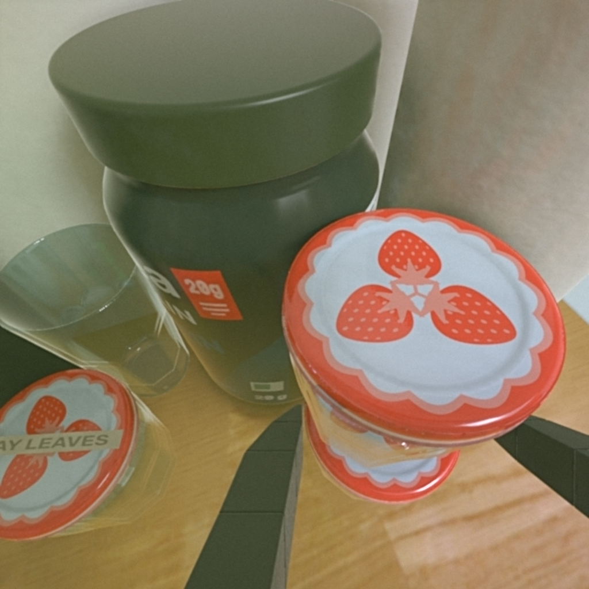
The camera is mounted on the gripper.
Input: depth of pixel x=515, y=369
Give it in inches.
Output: 3.2 inches
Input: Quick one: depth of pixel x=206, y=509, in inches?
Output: 8.8 inches
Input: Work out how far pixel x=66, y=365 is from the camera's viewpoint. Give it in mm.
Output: 232 millimetres
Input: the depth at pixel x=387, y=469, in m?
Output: 0.152 metres
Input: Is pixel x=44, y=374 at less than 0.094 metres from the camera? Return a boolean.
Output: false
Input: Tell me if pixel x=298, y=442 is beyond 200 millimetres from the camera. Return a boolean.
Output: false
